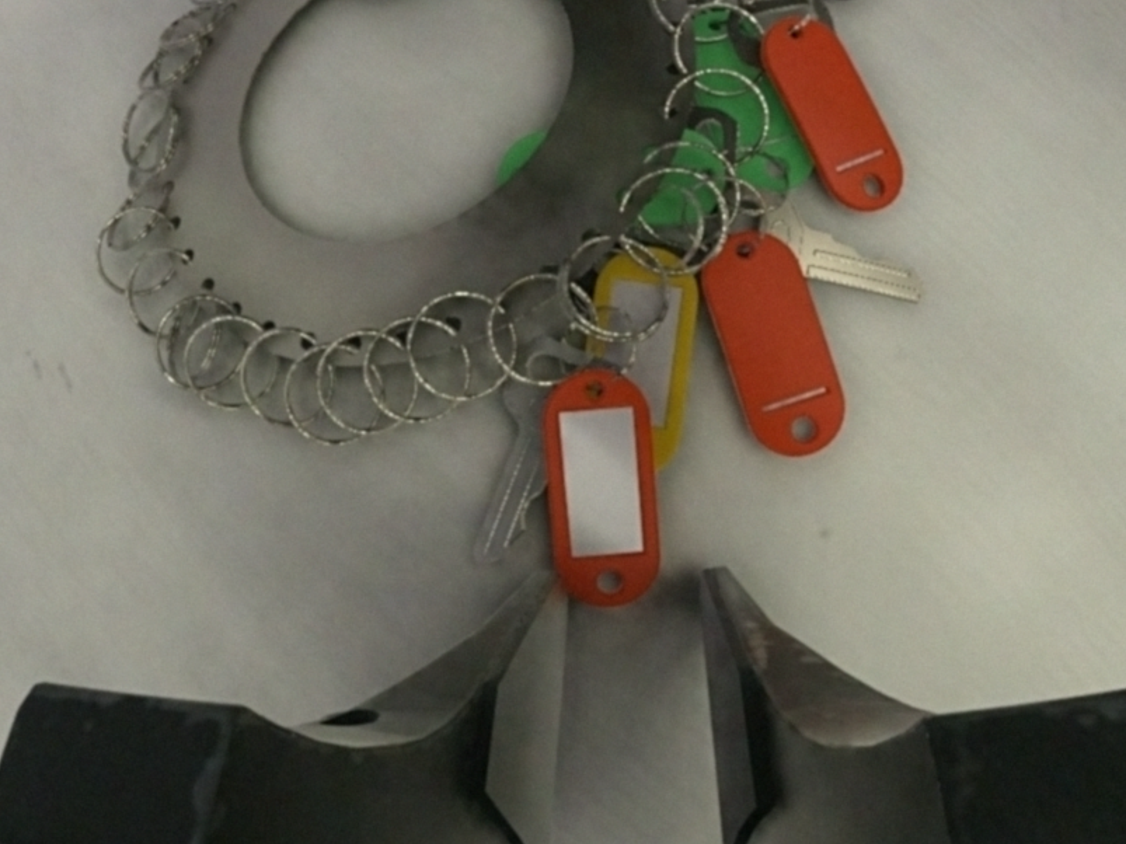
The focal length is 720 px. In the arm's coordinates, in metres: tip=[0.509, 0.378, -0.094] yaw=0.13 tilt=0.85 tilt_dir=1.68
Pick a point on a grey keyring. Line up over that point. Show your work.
Grey keyring: at (334, 281)
Spot straight below the gripper: (631, 562)
Gap right in the picture ~ -0.063 m
Gap up in the picture ~ 0.064 m
Picture right, in the arm's axes = (cos(yaw), sin(yaw)) = (cos(0.13), sin(0.13)) = (0.992, 0.130)
Picture up, in the arm's axes = (-sin(yaw), cos(yaw)) = (-0.130, 0.992)
Move = gap right * picture right + gap up * picture up = -0.063 * (0.992, 0.130) + 0.064 * (-0.130, 0.992) = (-0.071, 0.055) m
New position = tip + move = (0.509, 0.378) + (-0.071, 0.055) = (0.438, 0.433) m
Distance to move = sqrt((-0.071)**2 + 0.055**2) = 0.090 m
Lined up to begin with (within 0.02 m)? 0.090 >= 0.02, so no
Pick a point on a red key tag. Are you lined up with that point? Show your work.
Red key tag: at (767, 281)
Spot straight below the gripper: (631, 562)
Gap right in the picture ~ 0.031 m
Gap up in the picture ~ 0.058 m
Picture right, in the arm's axes = (cos(yaw), sin(yaw)) = (cos(0.13), sin(0.13)) = (0.992, 0.130)
Picture up, in the arm's axes = (-sin(yaw), cos(yaw)) = (-0.130, 0.992)
Move = gap right * picture right + gap up * picture up = 0.031 * (0.992, 0.130) + 0.058 * (-0.130, 0.992) = (0.023, 0.062) m
New position = tip + move = (0.509, 0.378) + (0.023, 0.062) = (0.532, 0.440) m
Distance to move = sqrt(0.023**2 + 0.062**2) = 0.066 m
Lined up (within 0.02 m)? 0.066 >= 0.02, so no
